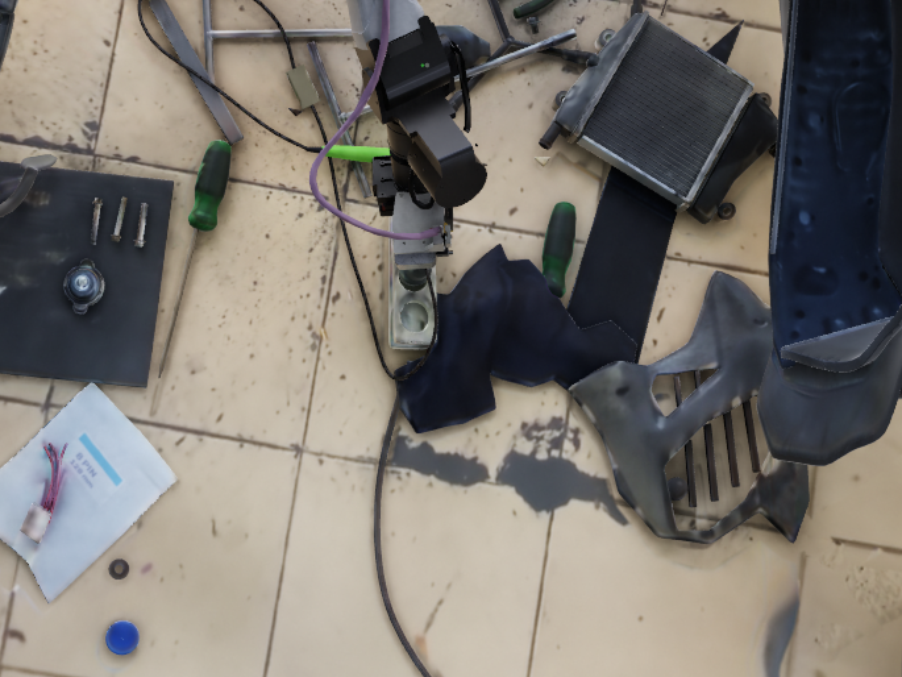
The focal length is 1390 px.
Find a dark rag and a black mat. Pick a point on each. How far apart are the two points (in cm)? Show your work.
Dark rag: pixel (476, 335), depth ~ 157.1 cm
Black mat: pixel (29, 264), depth ~ 159.4 cm
Difference across the image ~ 51.6 cm
Depth difference = 159.4 - 157.1 = 2.3 cm
Straight-line distance = sqrt(difference across the image**2 + depth difference**2) = sqrt(51.6**2 + 2.3**2) = 51.7 cm
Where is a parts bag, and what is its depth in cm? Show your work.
Position in the image: (88, 505)
Opposite edges: (12, 547), (136, 429)
Size in pixels = sqrt((136 - 12)**2 + (547 - 429)**2) = 171 px
Real size ~ 19.2 cm
Depth = focal length * real size / size in pixels = 1390 * 19.2 / 171 = 156.1 cm
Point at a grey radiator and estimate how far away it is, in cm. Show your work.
Position in the image: (637, 127)
Opposite edges: (584, 72), (738, 176)
Size in pixels = sqrt((738 - 584)**2 + (176 - 72)**2) = 186 px
Real size ~ 21.6 cm
Depth = focal length * real size / size in pixels = 1390 * 21.6 / 186 = 161.4 cm
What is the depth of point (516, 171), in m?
1.635
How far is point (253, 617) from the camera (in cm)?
157.4
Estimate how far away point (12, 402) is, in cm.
158.6
